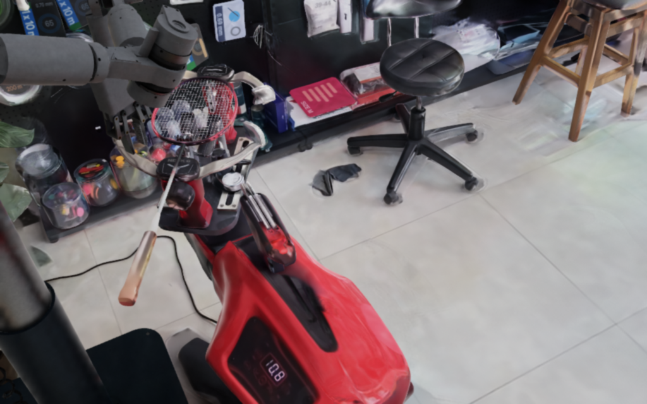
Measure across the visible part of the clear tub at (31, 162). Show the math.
Real span ~ 17.6 cm
Edges: (24, 183), (63, 161)
Span in pixels = sqrt((63 - 24)**2 + (183 - 161)**2) = 45 px
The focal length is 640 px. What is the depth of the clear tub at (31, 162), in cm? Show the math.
Depth = focal length * real span / span in pixels = 640 * 17.6 / 45 = 250.3 cm
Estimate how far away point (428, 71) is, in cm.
255.6
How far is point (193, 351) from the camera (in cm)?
220.7
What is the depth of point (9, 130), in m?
1.845
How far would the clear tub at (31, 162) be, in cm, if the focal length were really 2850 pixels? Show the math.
Depth = focal length * real span / span in pixels = 2850 * 17.6 / 45 = 1114.7 cm
